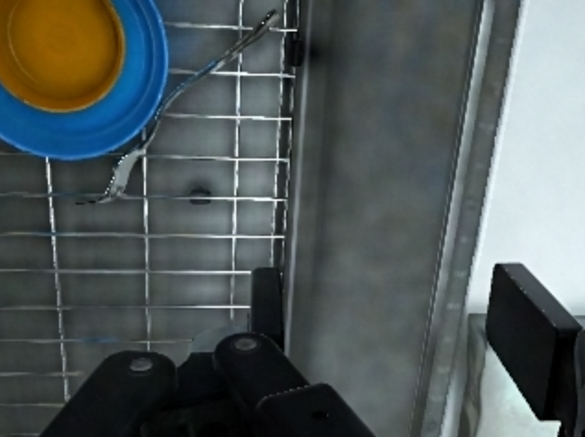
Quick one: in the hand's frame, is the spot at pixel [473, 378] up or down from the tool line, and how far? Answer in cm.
5.7 centimetres down
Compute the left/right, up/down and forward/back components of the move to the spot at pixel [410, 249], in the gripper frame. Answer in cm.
3.2 centimetres to the right, 3.0 centimetres down and 10.5 centimetres forward
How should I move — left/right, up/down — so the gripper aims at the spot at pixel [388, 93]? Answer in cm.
2.8 centimetres to the right and 2.8 centimetres up
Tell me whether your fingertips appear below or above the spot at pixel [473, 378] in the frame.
above
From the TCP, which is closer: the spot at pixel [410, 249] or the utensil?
the spot at pixel [410, 249]
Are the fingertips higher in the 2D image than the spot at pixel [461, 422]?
yes
